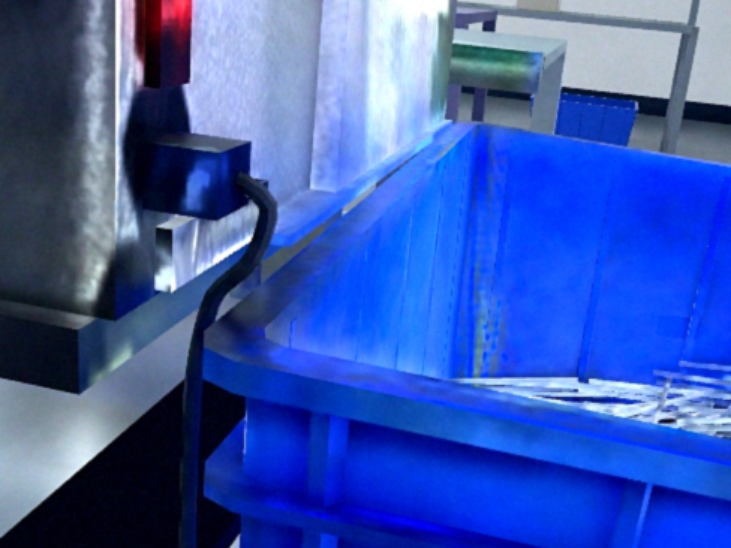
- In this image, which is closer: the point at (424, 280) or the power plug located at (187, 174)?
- the power plug located at (187, 174)
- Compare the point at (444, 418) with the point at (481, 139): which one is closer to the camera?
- the point at (444, 418)
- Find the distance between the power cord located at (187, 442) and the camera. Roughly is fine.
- 0.33 metres
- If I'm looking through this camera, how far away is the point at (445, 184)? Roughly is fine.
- 0.63 metres
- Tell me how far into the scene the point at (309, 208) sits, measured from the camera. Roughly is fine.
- 0.42 metres
